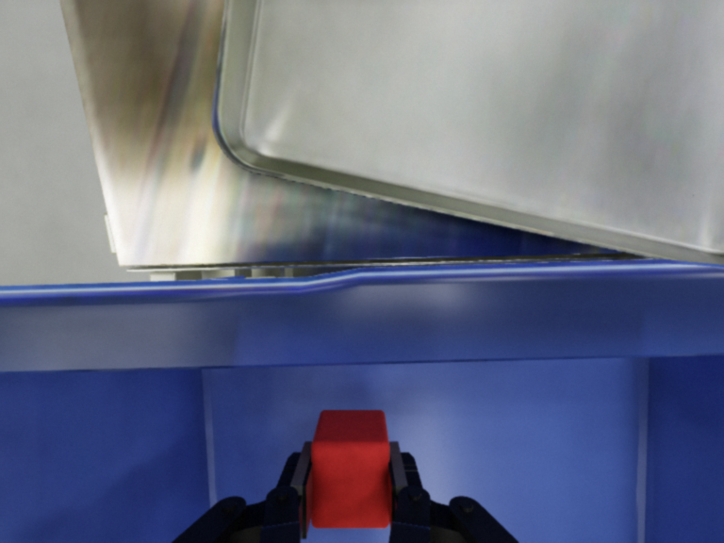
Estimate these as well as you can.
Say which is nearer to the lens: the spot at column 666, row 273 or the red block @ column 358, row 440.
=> The spot at column 666, row 273.
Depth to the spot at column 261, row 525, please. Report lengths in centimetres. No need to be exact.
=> 12 cm.
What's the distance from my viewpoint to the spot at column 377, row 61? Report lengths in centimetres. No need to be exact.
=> 20 cm.
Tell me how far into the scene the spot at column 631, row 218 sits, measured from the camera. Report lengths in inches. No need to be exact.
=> 9 in.
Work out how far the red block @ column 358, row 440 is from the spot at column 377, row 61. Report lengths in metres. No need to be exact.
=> 0.21 m.
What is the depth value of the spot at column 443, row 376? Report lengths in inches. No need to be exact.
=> 10 in.
